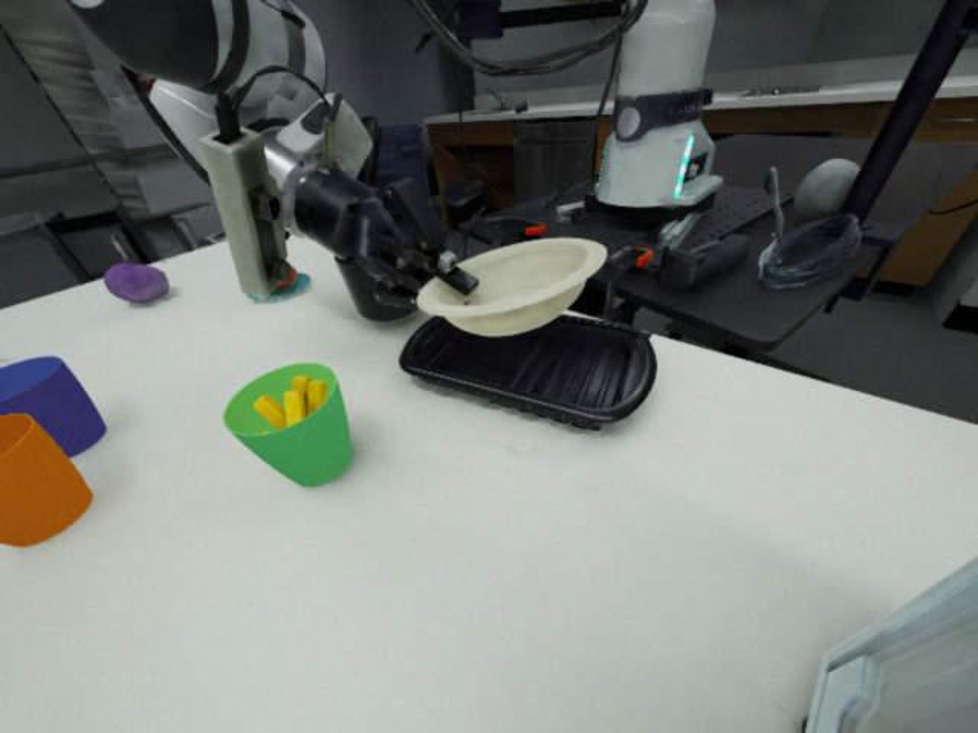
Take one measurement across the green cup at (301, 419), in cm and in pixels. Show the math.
Physical span ~ 9.8 cm
Edge pixels: (256, 378), (348, 462)
Span in the image = sqrt((348 - 256)**2 + (462 - 378)**2) = 125 px
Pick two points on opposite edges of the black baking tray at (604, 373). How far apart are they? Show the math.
Physical span ~ 25.1 cm
Edge pixels: (406, 343), (653, 384)
Span in the image = sqrt((653 - 406)**2 + (384 - 343)**2) = 250 px
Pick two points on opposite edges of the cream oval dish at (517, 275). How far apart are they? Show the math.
Physical span ~ 12.9 cm
Edge pixels: (435, 315), (604, 259)
Span in the image = sqrt((604 - 435)**2 + (315 - 259)**2) = 178 px
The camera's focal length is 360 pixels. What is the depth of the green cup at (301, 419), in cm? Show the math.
Depth = focal length * physical span / span in the image = 360 * 9.8 / 125 = 28.2 cm
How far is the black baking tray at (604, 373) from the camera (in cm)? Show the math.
Depth = focal length * physical span / span in the image = 360 * 25.1 / 250 = 36.1 cm
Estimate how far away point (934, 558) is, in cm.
21.4
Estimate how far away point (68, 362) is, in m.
0.49
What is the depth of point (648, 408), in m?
0.33
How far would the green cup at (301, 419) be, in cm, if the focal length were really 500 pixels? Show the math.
Depth = focal length * physical span / span in the image = 500 * 9.8 / 125 = 39.2 cm
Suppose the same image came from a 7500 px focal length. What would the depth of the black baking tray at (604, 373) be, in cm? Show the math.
Depth = focal length * physical span / span in the image = 7500 * 25.1 / 250 = 753.0 cm
